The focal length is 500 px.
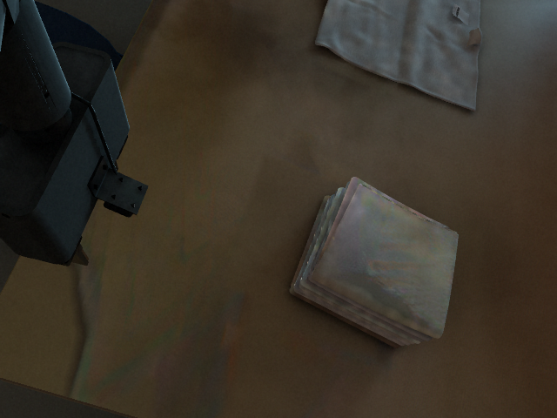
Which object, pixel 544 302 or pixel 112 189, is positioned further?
pixel 544 302

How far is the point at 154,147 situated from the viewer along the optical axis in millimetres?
680

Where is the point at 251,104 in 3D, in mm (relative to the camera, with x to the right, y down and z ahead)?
(-41, -156, 756)

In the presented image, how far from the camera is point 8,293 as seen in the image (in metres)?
0.556

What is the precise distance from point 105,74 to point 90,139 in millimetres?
47

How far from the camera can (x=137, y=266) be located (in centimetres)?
60.8

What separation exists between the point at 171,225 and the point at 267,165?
167mm

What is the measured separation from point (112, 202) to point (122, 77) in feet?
1.236

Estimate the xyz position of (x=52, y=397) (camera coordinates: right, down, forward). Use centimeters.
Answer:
(-52.4, 43.7, 117.2)

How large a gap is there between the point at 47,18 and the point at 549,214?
4.009ft

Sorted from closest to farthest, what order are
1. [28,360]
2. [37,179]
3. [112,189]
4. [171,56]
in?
[37,179]
[112,189]
[28,360]
[171,56]

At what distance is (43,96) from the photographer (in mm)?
289

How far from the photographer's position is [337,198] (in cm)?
66.5

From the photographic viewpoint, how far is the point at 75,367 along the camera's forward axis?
545 mm

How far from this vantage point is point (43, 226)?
32.3 centimetres

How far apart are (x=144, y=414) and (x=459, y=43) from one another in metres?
0.828

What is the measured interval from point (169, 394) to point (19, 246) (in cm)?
28.1

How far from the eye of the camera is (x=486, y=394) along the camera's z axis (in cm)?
67.4

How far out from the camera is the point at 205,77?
753 mm

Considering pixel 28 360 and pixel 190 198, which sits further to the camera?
pixel 190 198

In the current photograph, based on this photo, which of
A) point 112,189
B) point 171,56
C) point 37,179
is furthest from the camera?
point 171,56

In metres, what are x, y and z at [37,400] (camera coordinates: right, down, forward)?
(-0.554, 0.439, 1.161)

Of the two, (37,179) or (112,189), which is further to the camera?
(112,189)
